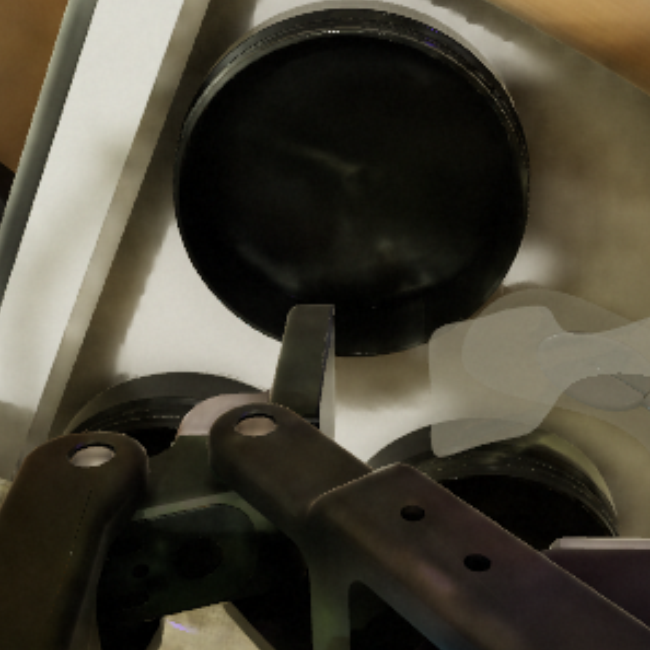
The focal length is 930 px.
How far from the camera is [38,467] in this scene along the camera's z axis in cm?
10.8

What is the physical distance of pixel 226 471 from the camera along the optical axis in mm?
110

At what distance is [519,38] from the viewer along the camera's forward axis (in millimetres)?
241

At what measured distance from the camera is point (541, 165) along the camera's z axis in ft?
0.848

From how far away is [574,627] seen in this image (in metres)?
0.075

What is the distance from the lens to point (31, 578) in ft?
0.297

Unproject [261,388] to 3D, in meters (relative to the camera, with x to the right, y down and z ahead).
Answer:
(-0.020, 0.020, 0.304)

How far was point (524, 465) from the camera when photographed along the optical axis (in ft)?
0.938

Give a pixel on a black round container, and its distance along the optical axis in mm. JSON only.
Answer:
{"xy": [325, 123], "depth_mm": 253}

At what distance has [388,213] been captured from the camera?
26.5 centimetres

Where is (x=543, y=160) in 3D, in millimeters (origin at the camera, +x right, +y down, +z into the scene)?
(62, -46, 258)

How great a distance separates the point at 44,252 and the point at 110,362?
85 mm

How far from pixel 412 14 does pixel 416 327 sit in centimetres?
8.6
